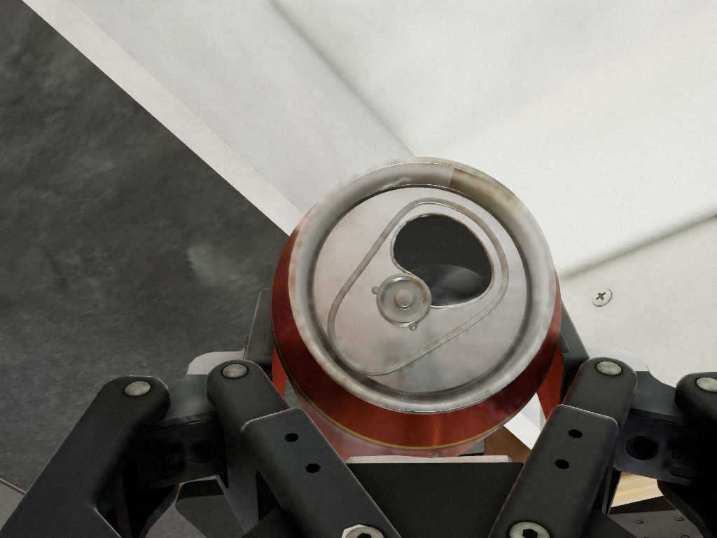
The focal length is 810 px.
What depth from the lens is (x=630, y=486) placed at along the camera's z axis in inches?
14.05

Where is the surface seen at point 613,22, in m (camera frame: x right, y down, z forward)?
(0.105, -0.101, 0.332)

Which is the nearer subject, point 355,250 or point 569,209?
point 355,250

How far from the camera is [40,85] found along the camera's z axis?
50.85 inches

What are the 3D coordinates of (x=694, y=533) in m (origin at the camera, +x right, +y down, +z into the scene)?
(0.223, 0.175, 0.534)

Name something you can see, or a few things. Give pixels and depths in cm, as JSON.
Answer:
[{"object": "orange-red soda can", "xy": [360, 335], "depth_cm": 16.4}]

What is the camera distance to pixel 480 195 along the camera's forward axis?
174mm

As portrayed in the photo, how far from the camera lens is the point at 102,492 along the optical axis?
0.449 feet

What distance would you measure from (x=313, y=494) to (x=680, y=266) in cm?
31.3

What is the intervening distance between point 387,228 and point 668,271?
0.267m

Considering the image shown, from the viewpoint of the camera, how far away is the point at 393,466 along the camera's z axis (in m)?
0.142

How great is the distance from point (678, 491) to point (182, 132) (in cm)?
20.0

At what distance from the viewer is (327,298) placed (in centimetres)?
16.7

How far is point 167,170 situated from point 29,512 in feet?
4.274

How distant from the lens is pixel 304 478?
0.130m

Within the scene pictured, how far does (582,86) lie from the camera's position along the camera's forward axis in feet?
1.167

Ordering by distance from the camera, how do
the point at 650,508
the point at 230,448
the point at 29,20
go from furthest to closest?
the point at 29,20 → the point at 650,508 → the point at 230,448

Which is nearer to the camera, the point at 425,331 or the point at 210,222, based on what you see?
the point at 425,331
